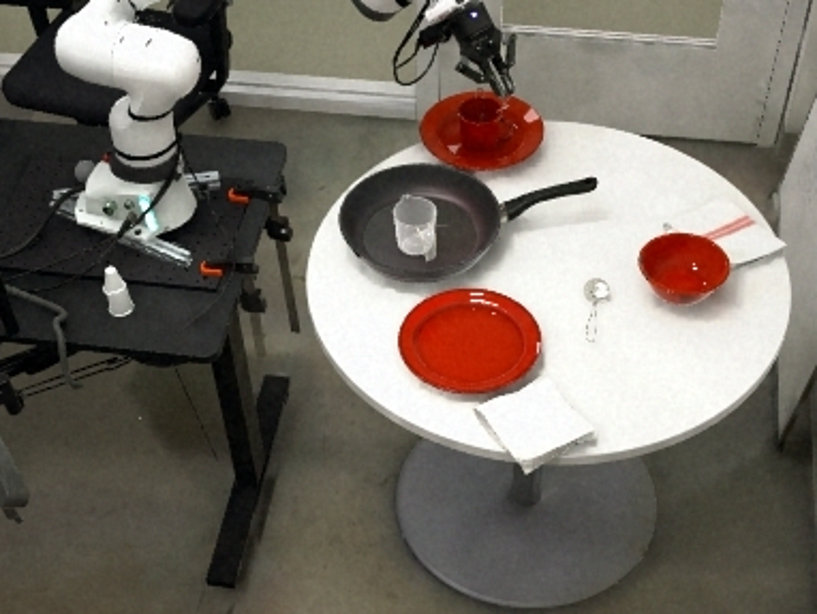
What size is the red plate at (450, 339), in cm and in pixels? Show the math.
Physical size ≈ 25.6 cm
Edges: (398, 341), (540, 341)
Size in the image = 540 − 398 = 142 px
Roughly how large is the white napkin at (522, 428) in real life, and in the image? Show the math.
Physical size ≈ 14.4 cm
Edges: (496, 443), (569, 404)
Size in the image = √((569 − 496)² + (443 − 404)²) = 83 px
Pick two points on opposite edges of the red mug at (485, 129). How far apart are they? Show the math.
Physical size ≈ 11.6 cm
Edges: (483, 96), (487, 151)
Size in the image = √((487 − 483)² + (151 − 96)²) = 55 px
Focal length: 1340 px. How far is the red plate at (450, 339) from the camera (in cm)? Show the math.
Depth = focal length × physical size ÷ size in the image = 1340 × 25.6 ÷ 142 = 241.6 cm
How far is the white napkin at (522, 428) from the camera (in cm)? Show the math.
Depth = focal length × physical size ÷ size in the image = 1340 × 14.4 ÷ 83 = 232.5 cm
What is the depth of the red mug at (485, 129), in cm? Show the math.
Depth = focal length × physical size ÷ size in the image = 1340 × 11.6 ÷ 55 = 282.6 cm
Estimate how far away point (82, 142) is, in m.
2.729
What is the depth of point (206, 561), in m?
3.045
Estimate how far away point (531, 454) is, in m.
2.241
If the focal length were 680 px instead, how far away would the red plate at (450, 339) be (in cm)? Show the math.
Depth = focal length × physical size ÷ size in the image = 680 × 25.6 ÷ 142 = 122.6 cm
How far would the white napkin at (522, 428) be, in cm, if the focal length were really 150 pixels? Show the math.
Depth = focal length × physical size ÷ size in the image = 150 × 14.4 ÷ 83 = 26.0 cm
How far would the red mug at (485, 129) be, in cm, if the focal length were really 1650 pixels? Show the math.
Depth = focal length × physical size ÷ size in the image = 1650 × 11.6 ÷ 55 = 348.0 cm
